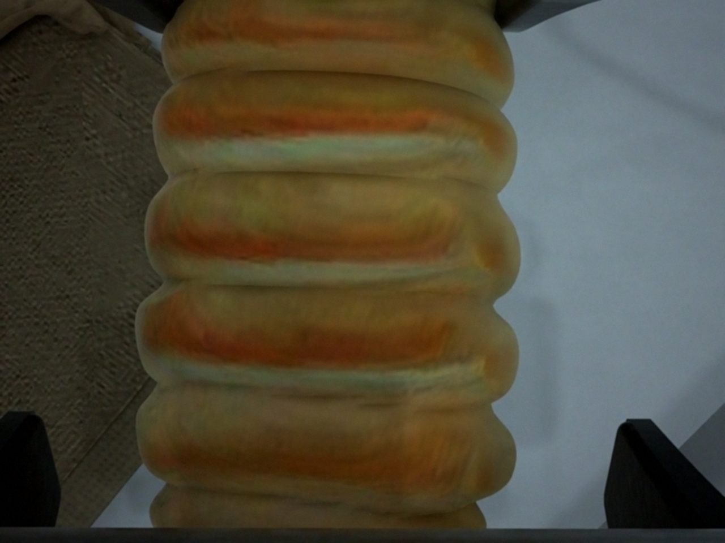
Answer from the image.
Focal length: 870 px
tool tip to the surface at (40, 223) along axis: 134 millimeters
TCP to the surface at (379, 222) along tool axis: 7 millimeters
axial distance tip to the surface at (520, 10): 32 millimeters
